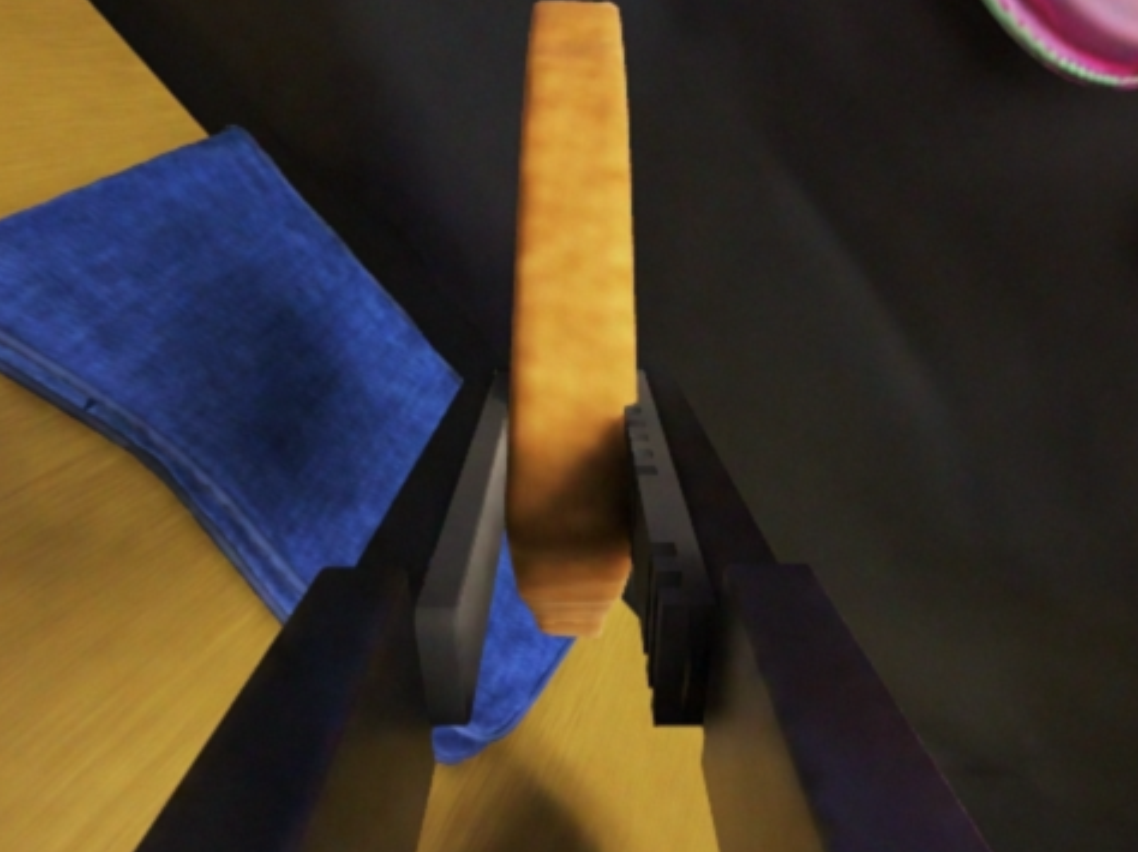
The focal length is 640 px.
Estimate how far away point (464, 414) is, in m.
0.08
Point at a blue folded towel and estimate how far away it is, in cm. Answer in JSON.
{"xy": [176, 370], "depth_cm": 30.1}
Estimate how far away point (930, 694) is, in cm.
44.8
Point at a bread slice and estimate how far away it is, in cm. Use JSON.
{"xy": [582, 493], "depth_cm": 7.5}
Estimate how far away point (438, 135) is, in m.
0.37
